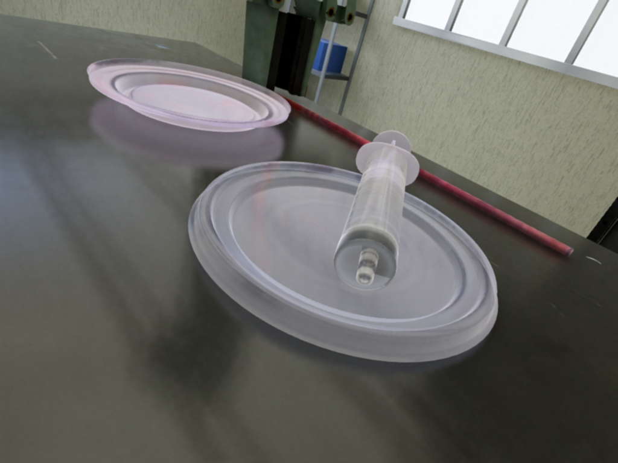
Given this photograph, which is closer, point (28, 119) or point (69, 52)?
point (28, 119)

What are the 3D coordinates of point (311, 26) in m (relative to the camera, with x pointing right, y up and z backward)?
(0.001, 0.137, -0.250)

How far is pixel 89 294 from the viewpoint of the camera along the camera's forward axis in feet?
0.265

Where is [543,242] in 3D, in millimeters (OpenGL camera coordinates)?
(103, -5, -165)

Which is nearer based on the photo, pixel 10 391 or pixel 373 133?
pixel 10 391

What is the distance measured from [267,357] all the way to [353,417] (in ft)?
0.068

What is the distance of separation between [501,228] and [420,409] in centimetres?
11.8

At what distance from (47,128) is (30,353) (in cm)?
10.8

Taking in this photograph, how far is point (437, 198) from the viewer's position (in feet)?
0.595

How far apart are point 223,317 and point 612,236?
82.8 cm

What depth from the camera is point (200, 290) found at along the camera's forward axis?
0.295ft

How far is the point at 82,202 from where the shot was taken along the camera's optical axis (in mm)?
108

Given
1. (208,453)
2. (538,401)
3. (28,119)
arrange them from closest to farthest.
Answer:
(208,453)
(538,401)
(28,119)

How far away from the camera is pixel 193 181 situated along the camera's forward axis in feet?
0.443

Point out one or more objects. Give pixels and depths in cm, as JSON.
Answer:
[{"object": "thin red stick", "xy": [507, 220], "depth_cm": 17.3}, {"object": "clear plastic syringe", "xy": [392, 161], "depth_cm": 13.8}, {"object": "pinkish translucent lid", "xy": [238, 112], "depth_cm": 20.9}]

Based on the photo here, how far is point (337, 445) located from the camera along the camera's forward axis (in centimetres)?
6.6

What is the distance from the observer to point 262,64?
0.789 feet

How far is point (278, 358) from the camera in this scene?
7.9 centimetres
